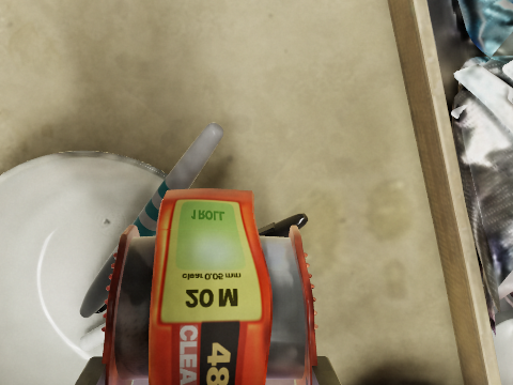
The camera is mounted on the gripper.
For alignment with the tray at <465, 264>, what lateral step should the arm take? 118 millimetres to the right
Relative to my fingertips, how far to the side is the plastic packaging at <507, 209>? 131 millimetres to the right
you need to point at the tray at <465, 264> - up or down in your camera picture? up
